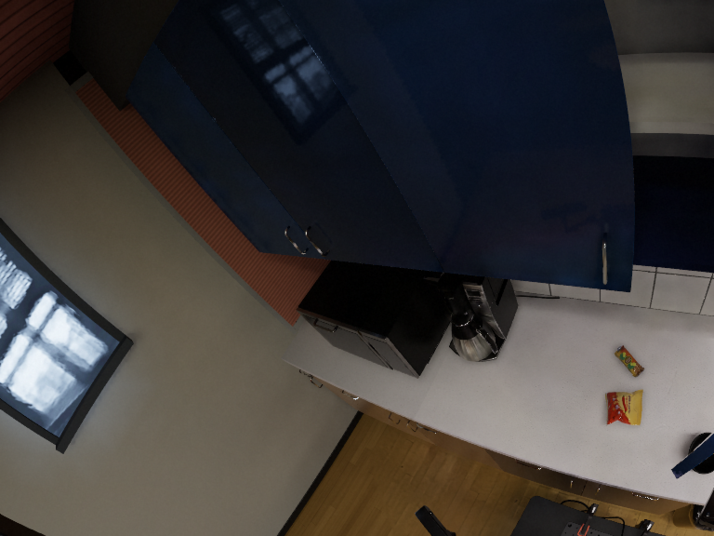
> So is the surface at (538, 170) further from the camera than 20 centimetres, would you say? True or false?
True
> How far from the camera would you say the surface at (548, 92) is?
It's 37.0 centimetres away.
> Looking at this photo, is the surface at (439, 196) farther from the camera than the surface at (508, 354)? True or false?
False
> Which one's further back, the surface at (357, 139) or the surface at (330, 80)?
The surface at (357, 139) is further away.
> How far does the surface at (522, 502) lie from the point of view of this shot?
That's 141.8 centimetres.
> What is the true 3D distance from the surface at (508, 354) to the surface at (357, 139)?
About 95.8 centimetres, straight-line.
> Could you tell me how far apart the surface at (330, 80) and the surface at (548, 92) really are?
Somewhere around 35.3 centimetres.
